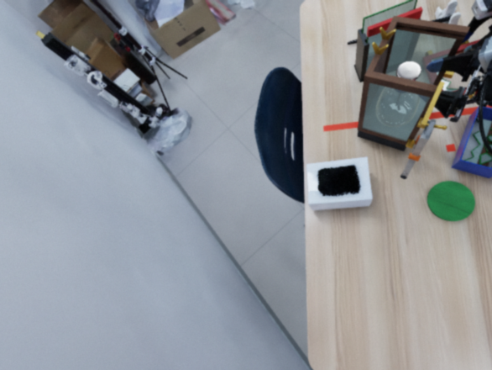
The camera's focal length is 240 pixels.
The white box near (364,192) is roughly 15.3cm across.
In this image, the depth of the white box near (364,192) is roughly 59.3cm.
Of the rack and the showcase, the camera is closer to the showcase.
